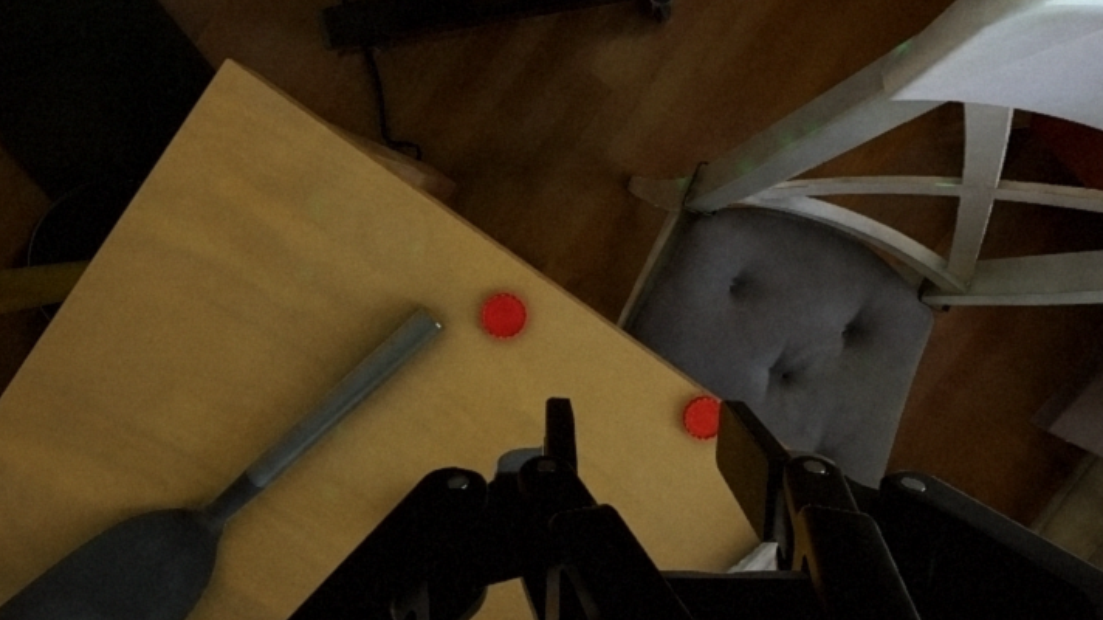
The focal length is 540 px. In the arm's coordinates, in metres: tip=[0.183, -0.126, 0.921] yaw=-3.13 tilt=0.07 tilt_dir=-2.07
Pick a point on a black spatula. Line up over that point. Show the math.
Black spatula: pixel (110, 614)
Going straight down, the gripper lands at: (544, 239)
Offset right in the image ~ -0.306 m
Offset up in the image ~ -0.208 m
Image right, in the arm's axes = (cos(yaw), sin(yaw)) = (cos(-3.13), sin(-3.13)) = (-1.000, -0.012)
Image up, in the arm's axes = (-sin(yaw), cos(yaw)) = (0.012, -1.000)
Move = offset right * image right + offset up * image up = -0.306 * (-1.000, -0.012) + (-0.208) * (0.012, -1.000) = (0.304, 0.212) m
New position = tip + move = (0.183, -0.126) + (0.304, 0.212) = (0.487, 0.086) m
Distance to move = sqrt(0.304**2 + 0.212**2) = 0.371 m
Lined up to begin with (within 0.02 m)? 0.371 >= 0.02, so no
